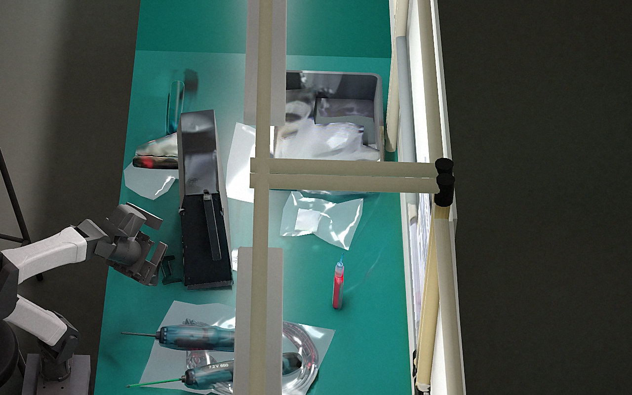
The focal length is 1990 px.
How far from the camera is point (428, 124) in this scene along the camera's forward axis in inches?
152.49

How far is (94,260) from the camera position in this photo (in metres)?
6.036

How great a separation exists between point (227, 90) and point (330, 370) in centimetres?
104.9

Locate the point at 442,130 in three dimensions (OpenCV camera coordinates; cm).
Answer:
(25.1, -13.4, 395.4)

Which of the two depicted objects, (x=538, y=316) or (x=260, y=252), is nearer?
(x=260, y=252)

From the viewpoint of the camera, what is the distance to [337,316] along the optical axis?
461.4 cm

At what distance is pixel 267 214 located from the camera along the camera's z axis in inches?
139.08

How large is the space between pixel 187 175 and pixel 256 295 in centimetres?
121.1

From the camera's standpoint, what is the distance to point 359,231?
4.843 meters

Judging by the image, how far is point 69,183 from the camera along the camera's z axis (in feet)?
20.681

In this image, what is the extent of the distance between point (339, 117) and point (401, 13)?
463 mm

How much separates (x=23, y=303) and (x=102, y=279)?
1786mm

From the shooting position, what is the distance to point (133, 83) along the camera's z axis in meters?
5.248

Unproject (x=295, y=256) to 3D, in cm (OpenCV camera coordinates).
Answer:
(-4.9, 14.2, 476.3)

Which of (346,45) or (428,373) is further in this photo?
(346,45)

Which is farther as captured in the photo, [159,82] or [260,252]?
[159,82]

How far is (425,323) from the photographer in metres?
3.834
